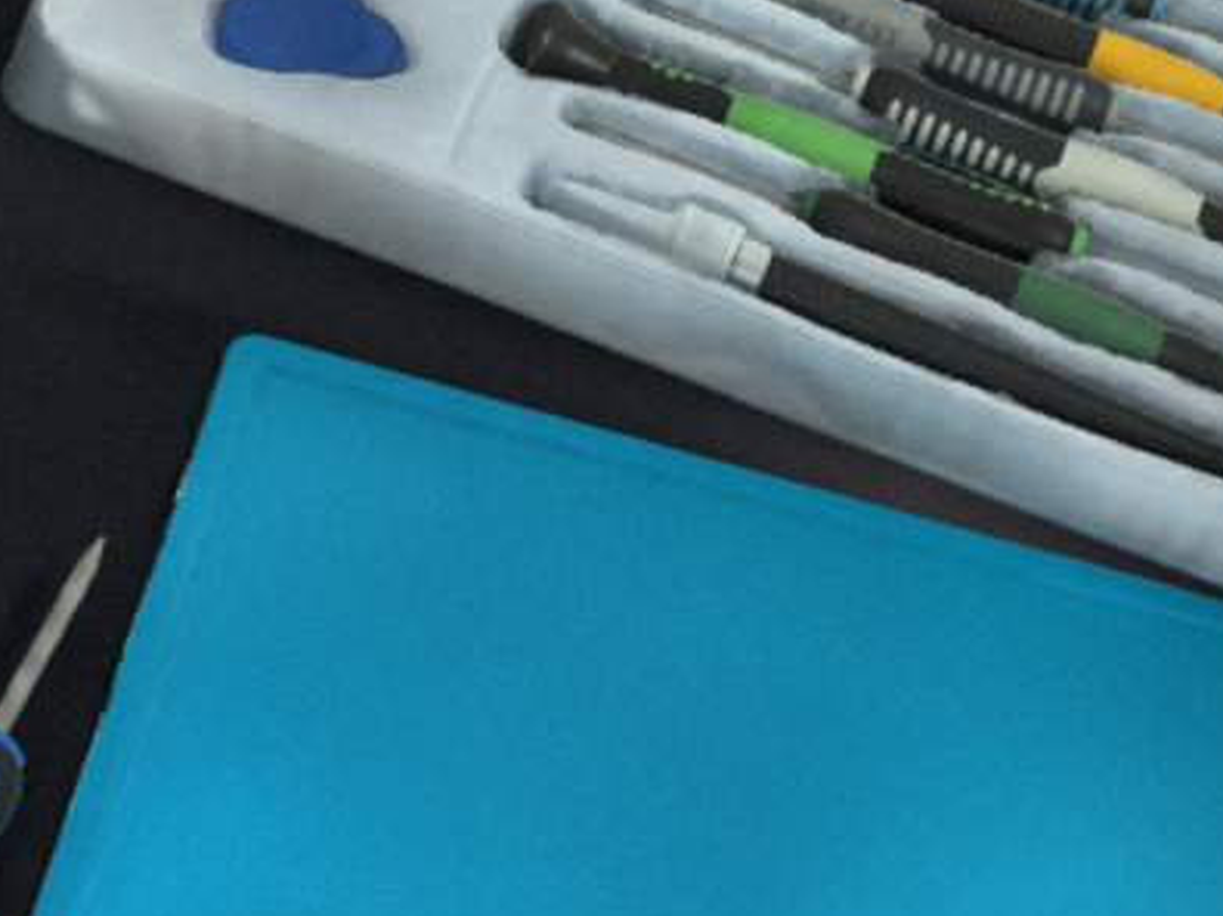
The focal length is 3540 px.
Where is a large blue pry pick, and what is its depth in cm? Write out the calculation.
Location: (301, 1)
Edges: (217, 9), (393, 24)
Apparent size = sqrt((393 - 217)**2 + (24 - 9)**2) = 177 px
Actual size ~ 2.8 cm
Distance from the camera = focal length * actual size / apparent size = 3540 * 2.8 / 177 = 56.0 cm
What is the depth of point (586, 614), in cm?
51.9
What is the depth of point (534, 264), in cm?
55.3
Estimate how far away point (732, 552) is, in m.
0.54
